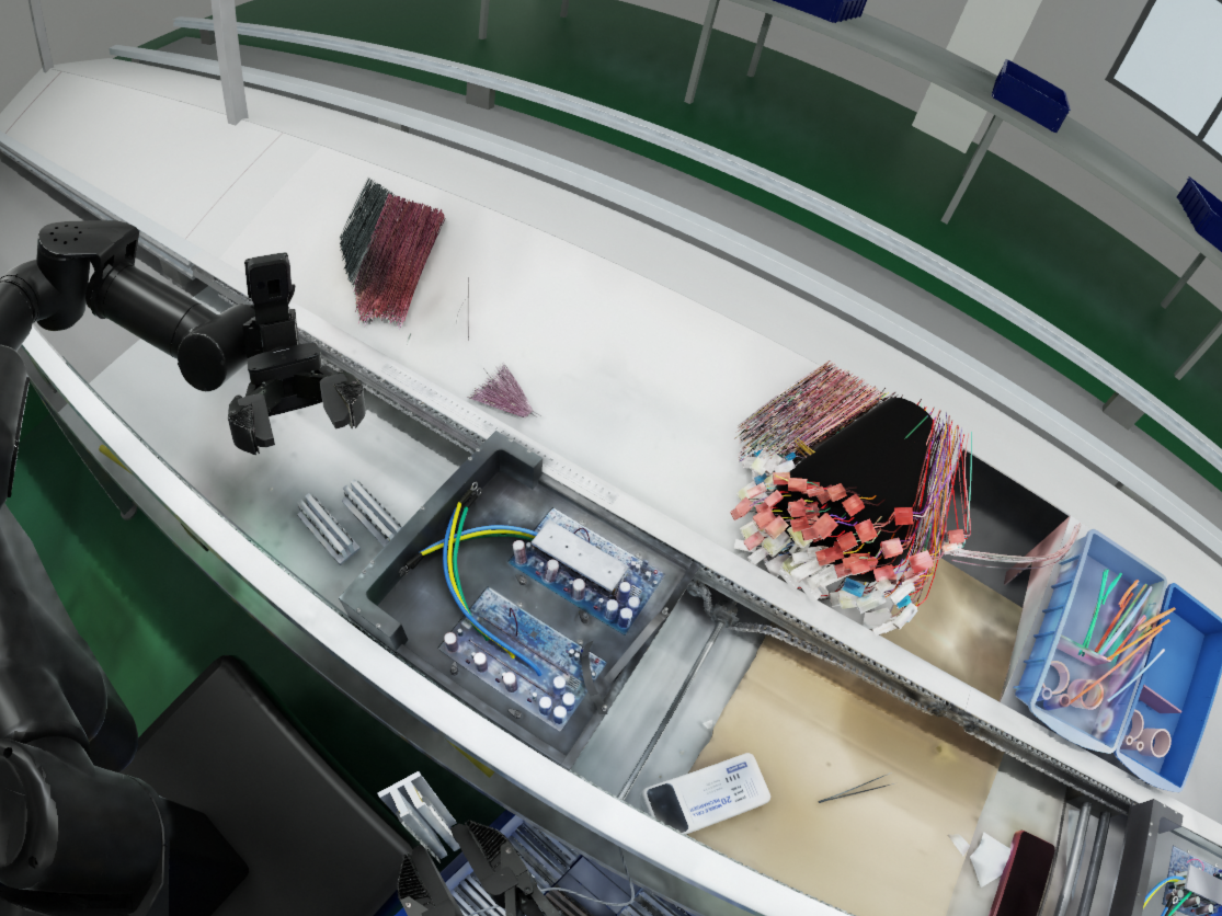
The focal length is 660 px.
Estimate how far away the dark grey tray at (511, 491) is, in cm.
75.0
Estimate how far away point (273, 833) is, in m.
0.892
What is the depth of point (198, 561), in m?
0.764
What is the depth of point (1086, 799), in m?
0.814
